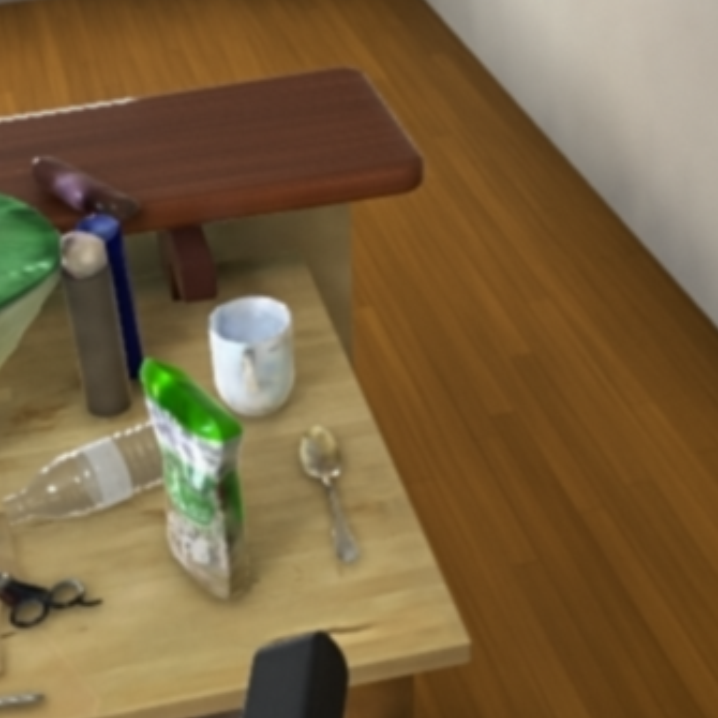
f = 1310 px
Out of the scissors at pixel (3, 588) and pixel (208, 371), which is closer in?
Checking the scissors at pixel (3, 588) against pixel (208, 371), the one with less depth is the scissors at pixel (3, 588).
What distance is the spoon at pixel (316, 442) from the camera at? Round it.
The spoon at pixel (316, 442) lies at roughly 1.2 meters from the camera.
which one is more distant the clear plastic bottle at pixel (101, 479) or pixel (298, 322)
Comparing pixel (298, 322) and the clear plastic bottle at pixel (101, 479), the more distant object is pixel (298, 322).
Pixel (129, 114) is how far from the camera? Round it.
Relative to the camera, pixel (129, 114) sits at a depth of 1.5 meters.
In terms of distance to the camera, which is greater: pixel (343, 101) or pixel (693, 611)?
In this photo, of pixel (343, 101) and pixel (693, 611), the more distant one is pixel (693, 611).
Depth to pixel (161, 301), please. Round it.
Pixel (161, 301) has a depth from the camera of 1.5 meters.
